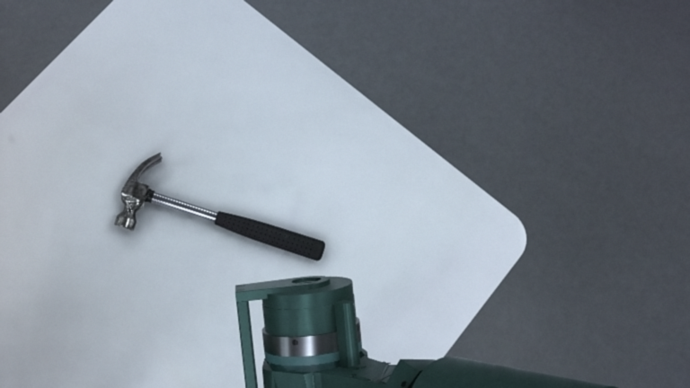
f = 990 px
The hammer @ column 143, row 192 appears at a camera distance of 45.7 inches.
By my estimate, the spot at column 669, row 233 is 80.3 inches from the camera.
From the lens, the spot at column 78, row 275 is about 45.2 inches away.
